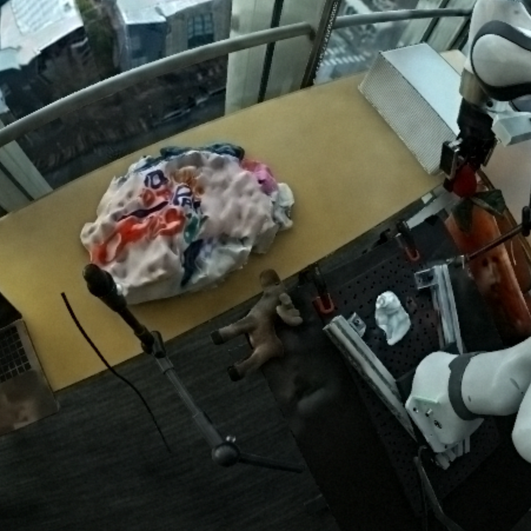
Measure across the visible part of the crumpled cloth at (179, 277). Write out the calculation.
Real span ≈ 22.6 cm
Edge pixels: (147, 301), (237, 238)
Span in the image = √((237 - 147)² + (301 - 238)²) = 110 px
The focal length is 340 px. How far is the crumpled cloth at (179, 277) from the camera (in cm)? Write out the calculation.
Distance = focal length · real span / span in the image = 340 · 22.6 / 110 = 69.9 cm
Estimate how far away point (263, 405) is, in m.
1.284
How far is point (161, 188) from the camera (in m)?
0.657
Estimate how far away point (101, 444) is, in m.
1.180
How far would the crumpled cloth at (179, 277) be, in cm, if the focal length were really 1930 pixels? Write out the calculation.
Distance = focal length · real span / span in the image = 1930 · 22.6 / 110 = 396.5 cm
